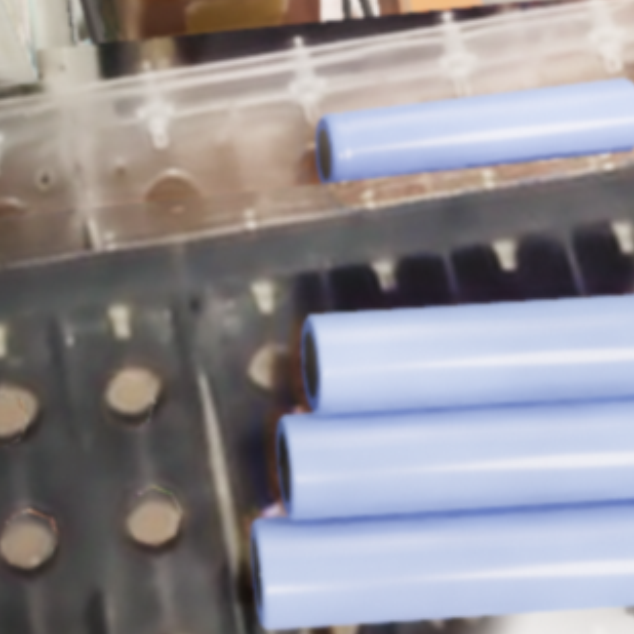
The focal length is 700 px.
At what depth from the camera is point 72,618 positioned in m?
0.126

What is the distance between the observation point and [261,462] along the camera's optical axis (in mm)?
137

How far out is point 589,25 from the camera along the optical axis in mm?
186

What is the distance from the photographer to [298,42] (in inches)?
6.74

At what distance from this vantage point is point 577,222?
0.156 meters

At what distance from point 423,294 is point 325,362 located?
0.110ft

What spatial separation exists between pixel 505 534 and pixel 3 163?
129mm

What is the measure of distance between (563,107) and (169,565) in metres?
0.125

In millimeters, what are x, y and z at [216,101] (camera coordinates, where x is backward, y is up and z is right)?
(-165, 51, -25)

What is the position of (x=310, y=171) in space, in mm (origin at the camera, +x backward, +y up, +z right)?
(-167, 34, -3)

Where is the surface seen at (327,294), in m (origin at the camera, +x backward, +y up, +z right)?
(-0.144, 0.005, 0.001)

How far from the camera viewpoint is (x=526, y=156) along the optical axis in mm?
163

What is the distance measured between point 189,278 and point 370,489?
0.053 m

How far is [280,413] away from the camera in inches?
5.45

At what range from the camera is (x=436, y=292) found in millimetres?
148

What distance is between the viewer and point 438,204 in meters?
0.151
